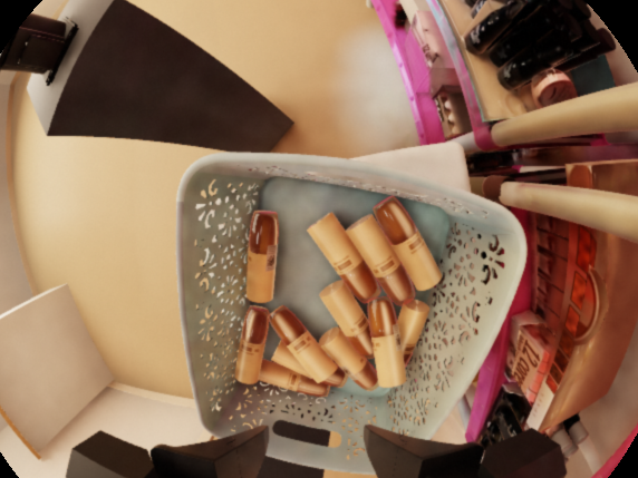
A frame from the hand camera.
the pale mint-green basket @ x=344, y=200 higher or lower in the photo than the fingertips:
higher
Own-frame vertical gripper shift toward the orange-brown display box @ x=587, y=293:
up
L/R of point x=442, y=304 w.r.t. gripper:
right
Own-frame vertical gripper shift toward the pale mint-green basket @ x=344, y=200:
up
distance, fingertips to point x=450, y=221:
20.2 cm
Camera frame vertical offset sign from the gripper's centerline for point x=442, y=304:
up
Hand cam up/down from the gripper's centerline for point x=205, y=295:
up
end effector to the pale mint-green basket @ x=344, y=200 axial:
8.2 cm
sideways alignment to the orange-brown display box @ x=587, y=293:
right: 26.2 cm
